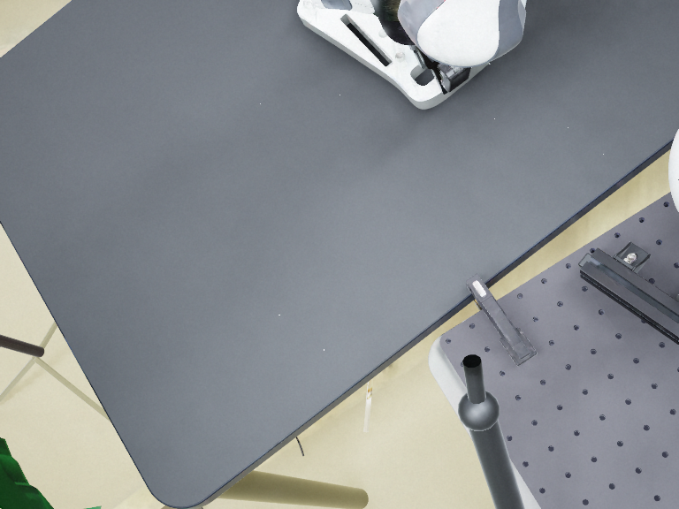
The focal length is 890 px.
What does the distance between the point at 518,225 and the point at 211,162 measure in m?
0.388

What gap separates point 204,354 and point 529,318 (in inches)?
14.64

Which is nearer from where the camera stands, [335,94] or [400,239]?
[400,239]

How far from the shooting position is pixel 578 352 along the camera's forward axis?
913 mm

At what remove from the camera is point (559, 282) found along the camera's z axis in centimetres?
93.9

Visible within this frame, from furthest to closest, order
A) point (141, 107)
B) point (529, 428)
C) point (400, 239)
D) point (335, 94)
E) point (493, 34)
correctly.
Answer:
point (141, 107), point (335, 94), point (400, 239), point (529, 428), point (493, 34)

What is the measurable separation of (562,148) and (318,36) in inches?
13.42

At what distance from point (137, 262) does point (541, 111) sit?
0.514m

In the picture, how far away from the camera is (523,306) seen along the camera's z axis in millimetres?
942

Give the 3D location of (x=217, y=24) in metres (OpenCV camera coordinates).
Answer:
(-0.161, -0.302, 1.162)

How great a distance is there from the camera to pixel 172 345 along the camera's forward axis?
1.043 meters

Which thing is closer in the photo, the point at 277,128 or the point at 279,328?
the point at 279,328

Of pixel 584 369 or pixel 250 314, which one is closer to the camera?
pixel 584 369

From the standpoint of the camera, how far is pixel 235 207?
42.31 inches

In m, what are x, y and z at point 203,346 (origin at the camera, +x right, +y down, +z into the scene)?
(-0.158, 0.108, 1.032)

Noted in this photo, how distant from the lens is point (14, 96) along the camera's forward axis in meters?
1.219

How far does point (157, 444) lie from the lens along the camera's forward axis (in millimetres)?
1012

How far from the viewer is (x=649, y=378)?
887 millimetres

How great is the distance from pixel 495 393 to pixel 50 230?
0.601 meters

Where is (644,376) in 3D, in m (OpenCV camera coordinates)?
(0.306, 0.122, 0.888)

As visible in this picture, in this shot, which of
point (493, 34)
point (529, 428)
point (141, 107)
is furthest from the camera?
point (141, 107)

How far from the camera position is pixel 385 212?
1019mm

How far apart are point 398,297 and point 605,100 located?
0.319 meters
